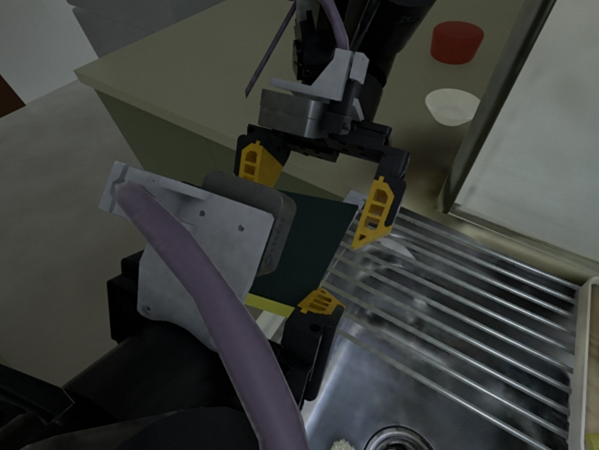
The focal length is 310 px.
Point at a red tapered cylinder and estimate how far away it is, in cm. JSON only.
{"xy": [456, 49], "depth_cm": 65.2}
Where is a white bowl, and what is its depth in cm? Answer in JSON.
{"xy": [454, 106], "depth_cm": 57.4}
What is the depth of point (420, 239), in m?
0.406
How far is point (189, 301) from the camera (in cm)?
13.7
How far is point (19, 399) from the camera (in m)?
0.074
